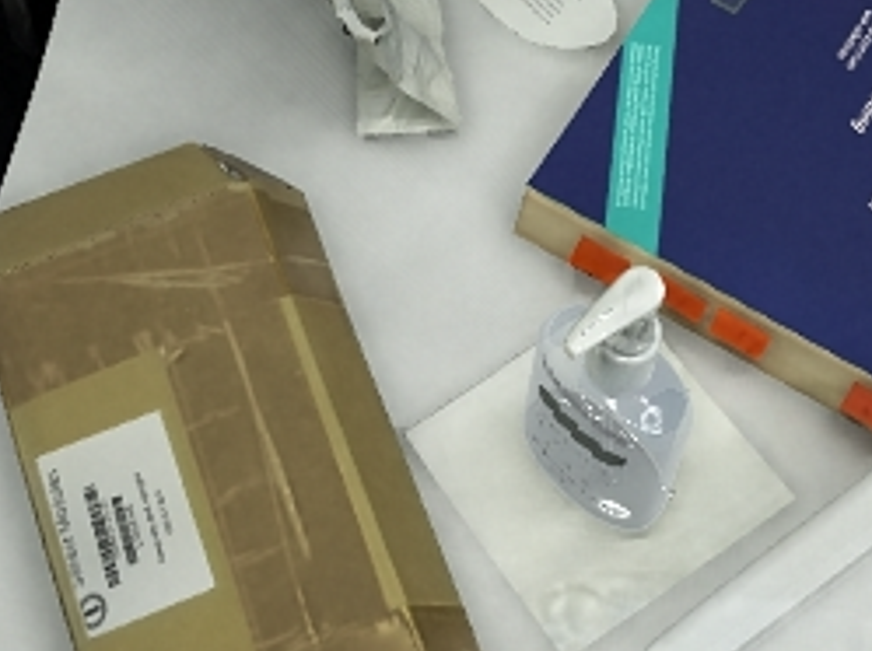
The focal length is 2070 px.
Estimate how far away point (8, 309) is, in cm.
84.4
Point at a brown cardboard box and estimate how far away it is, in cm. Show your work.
Pixel: (173, 407)
Edges: (59, 597), (409, 470)
Size in pixels = sqrt((409 - 59)^2 + (597 - 470)^2) = 372 px
Actual size: about 14.2 cm
Depth = focal length * actual size / size in pixels = 2070 * 14.2 / 372 = 79.0 cm
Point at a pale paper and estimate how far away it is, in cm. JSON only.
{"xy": [705, 498], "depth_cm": 88.7}
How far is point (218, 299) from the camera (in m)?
0.844
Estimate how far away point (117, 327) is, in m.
0.839
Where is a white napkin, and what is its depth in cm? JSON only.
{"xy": [407, 92], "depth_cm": 93.2}
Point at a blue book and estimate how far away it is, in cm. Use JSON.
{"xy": [849, 183], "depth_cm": 92.6}
